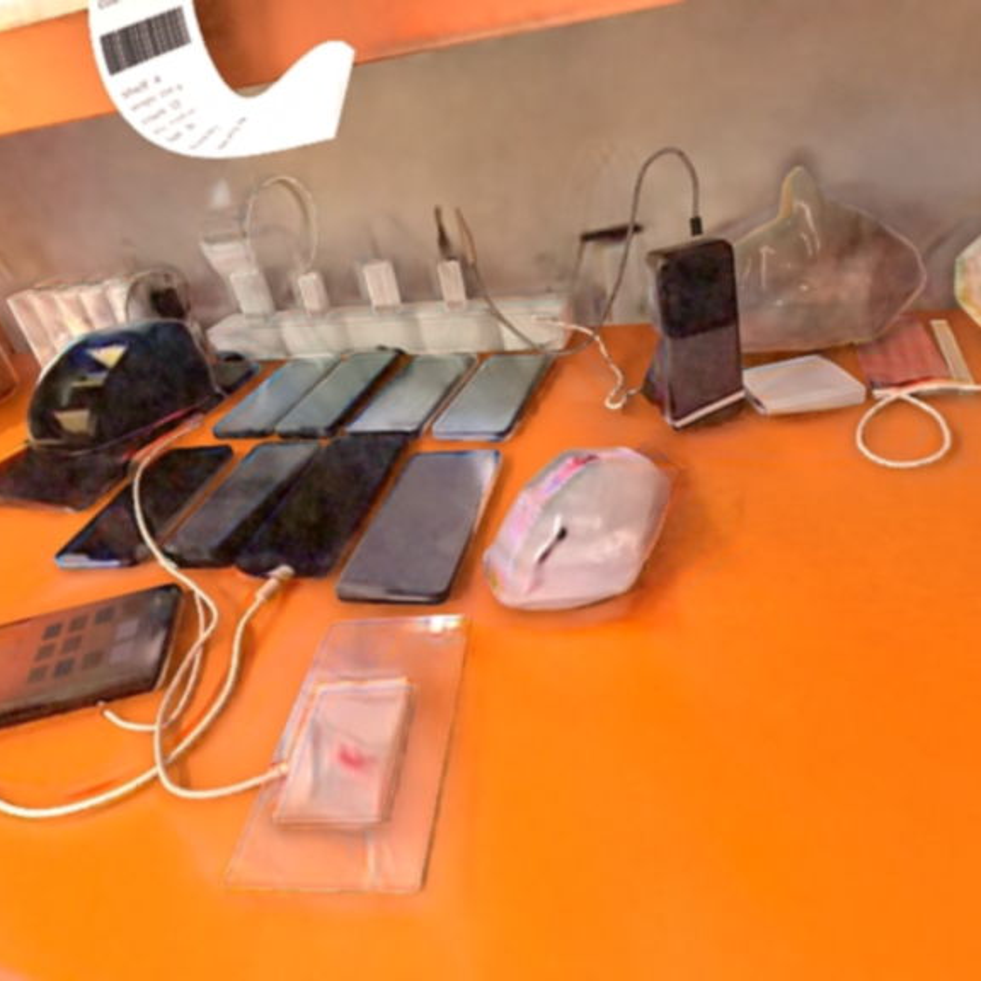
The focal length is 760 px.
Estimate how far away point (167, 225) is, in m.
0.88
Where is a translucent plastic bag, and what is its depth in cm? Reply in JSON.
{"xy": [785, 293], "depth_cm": 59.0}
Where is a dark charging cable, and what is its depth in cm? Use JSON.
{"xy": [682, 155], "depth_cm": 50.5}
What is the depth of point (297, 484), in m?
0.58
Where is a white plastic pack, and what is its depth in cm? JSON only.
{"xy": [608, 508], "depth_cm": 40.7}
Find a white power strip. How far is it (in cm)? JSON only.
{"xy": [416, 324], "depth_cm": 76.9}
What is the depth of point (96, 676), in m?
0.43
